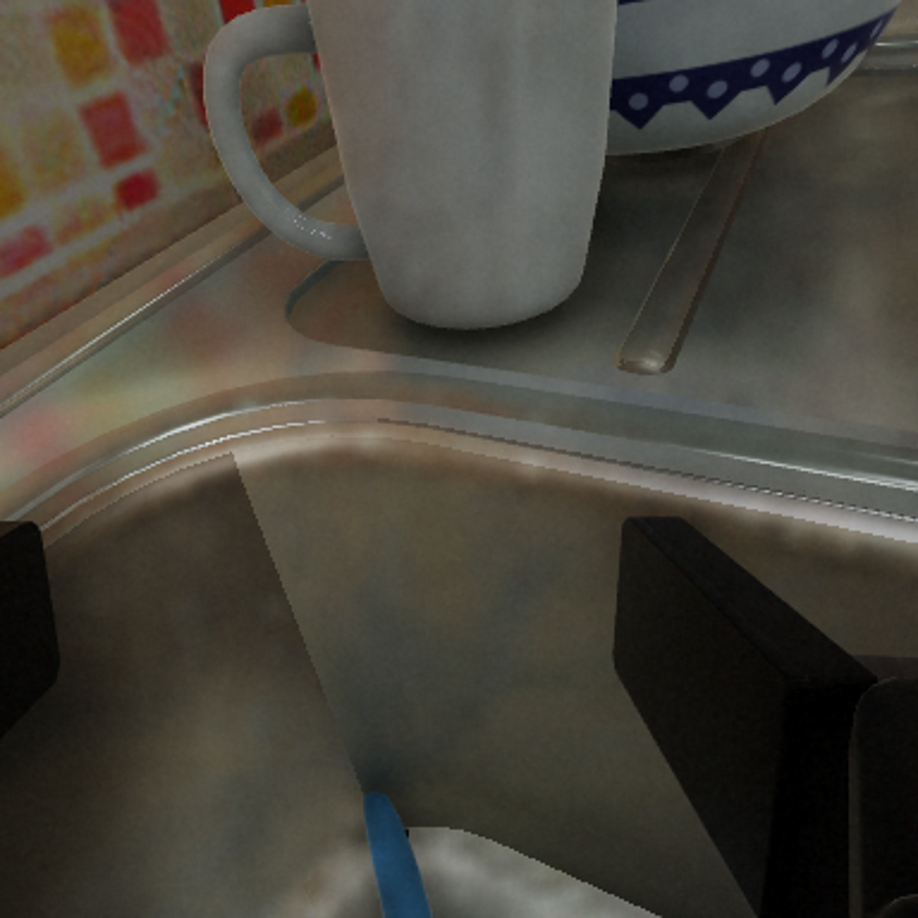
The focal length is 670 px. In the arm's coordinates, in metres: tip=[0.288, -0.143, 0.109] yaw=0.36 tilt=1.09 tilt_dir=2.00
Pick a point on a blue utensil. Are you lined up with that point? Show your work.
Blue utensil: at (402, 895)
Where the gripper would land if lowered straight down: below the picture
Gap right in the picture ≈ -0.010 m
Gap up in the picture ≈ 0.002 m
Picture right, in the arm's axes = (cos(yaw), sin(yaw)) = (cos(0.36), sin(0.36)) = (0.936, 0.352)
Picture up, in the arm's axes = (-sin(yaw), cos(yaw)) = (-0.352, 0.936)
Move = gap right · picture right + gap up · picture up = -0.010 · (0.936, 0.352) + 0.002 · (-0.352, 0.936) = (-0.010, -0.002) m
New position = tip + move = (0.288, -0.143) + (-0.010, -0.002) = (0.278, -0.145) m
Length of the move = √((-0.010)² + (-0.002)²) = 0.010 m
Lined up (within 0.02 m)? 0.010 < 0.02, so yes
